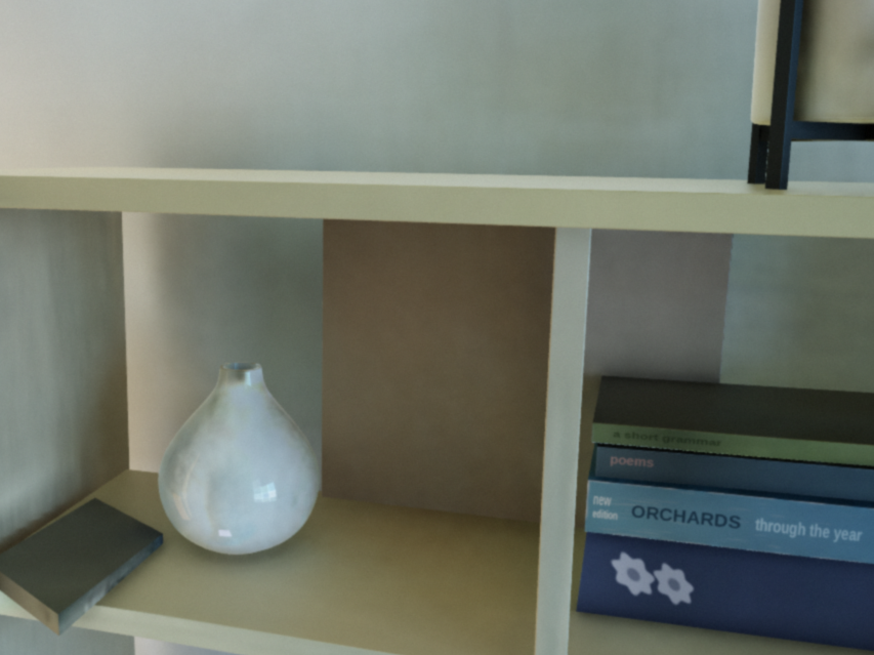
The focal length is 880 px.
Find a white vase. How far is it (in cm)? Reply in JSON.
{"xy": [246, 449], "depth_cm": 59.6}
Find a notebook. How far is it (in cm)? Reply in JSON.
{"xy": [49, 589], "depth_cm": 54.5}
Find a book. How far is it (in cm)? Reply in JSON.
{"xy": [644, 405], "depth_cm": 57.3}
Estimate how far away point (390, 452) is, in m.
0.710
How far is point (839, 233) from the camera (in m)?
0.379
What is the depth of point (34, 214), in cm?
63.7
